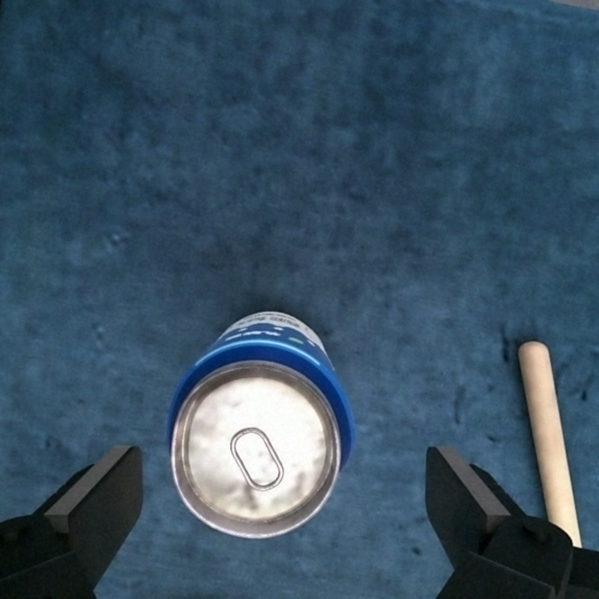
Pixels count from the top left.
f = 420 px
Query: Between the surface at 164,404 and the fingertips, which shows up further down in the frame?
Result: In the frame, the fingertips appear further down.
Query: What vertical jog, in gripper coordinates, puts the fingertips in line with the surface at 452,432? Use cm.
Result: Move the gripper 3.5 centimetres down.
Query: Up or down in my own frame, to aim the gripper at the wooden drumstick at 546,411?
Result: Move down.
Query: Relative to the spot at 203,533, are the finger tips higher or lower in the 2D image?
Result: In the 2D image, the finger tips appear higher than the spot at 203,533.
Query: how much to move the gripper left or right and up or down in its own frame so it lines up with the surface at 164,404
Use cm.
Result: Move 7.4 centimetres left and 1.8 centimetres down.
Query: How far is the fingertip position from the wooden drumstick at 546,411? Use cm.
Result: Close to 17.4 centimetres.
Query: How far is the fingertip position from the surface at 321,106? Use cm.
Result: Close to 18.9 centimetres.
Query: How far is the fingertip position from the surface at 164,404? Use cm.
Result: Close to 13.5 centimetres.
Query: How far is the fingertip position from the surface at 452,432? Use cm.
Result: Close to 15.3 centimetres.
